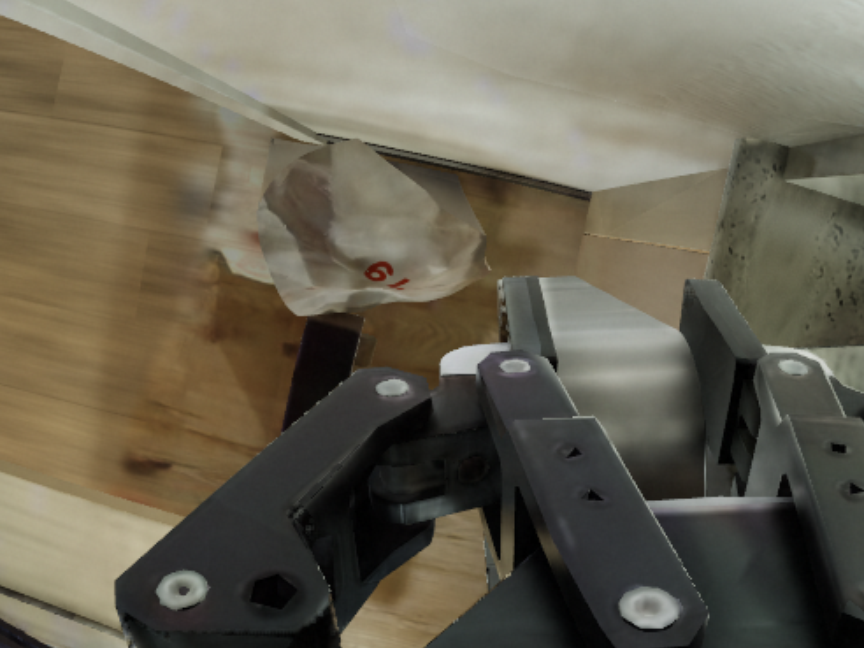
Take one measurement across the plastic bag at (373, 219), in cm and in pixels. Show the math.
Physical span: about 26.1 cm
Endpoints: (258, 228), (473, 213)
Span in pixels = sqrt((473 - 258)^2 + (228 - 213)^2) = 216 px
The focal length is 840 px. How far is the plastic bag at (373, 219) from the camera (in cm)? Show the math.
Depth = focal length * physical span / span in pixels = 840 * 26.1 / 216 = 101.5 cm
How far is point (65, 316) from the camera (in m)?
1.239
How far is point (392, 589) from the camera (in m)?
1.350
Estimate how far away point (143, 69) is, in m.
0.553
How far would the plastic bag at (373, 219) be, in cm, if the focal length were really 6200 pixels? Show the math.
Depth = focal length * physical span / span in pixels = 6200 * 26.1 / 216 = 749.2 cm
